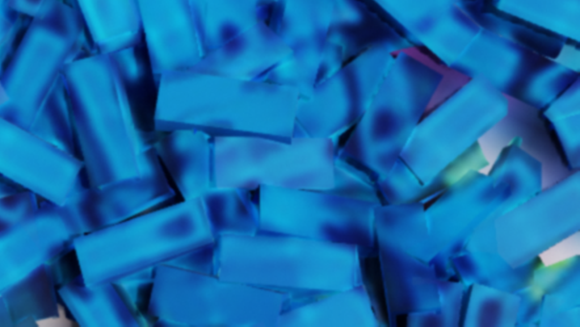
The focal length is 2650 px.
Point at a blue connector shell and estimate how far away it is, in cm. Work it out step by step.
Pixel: (206, 100)
Edges: (157, 99), (295, 117)
Size in pixels = sqrt((295 - 157)^2 + (117 - 99)^2) = 139 px
Actual size: about 2.4 cm
Distance = focal length * actual size / size in pixels = 2650 * 2.4 / 139 = 45.8 cm
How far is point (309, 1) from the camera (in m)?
0.475
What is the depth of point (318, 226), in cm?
45.9
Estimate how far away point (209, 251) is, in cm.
46.0
